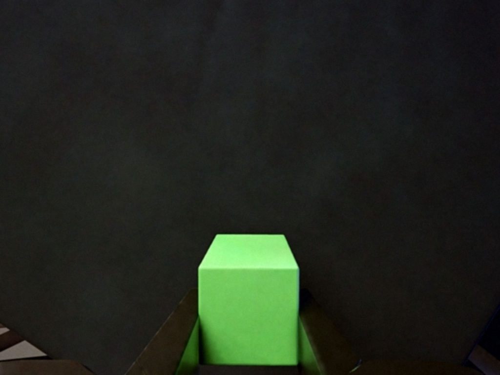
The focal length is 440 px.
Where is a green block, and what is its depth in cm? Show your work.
Location: (254, 271)
Edge pixels: (198, 299), (298, 300)
Size in the image = √((298 - 198)² + (300 - 299)²) = 100 px
Actual size ≈ 2.8 cm
Depth = focal length × actual size / size in the image = 440 × 2.8 / 100 = 12.3 cm
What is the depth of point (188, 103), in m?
0.218
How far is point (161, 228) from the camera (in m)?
0.219
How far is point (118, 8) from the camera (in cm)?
21.9
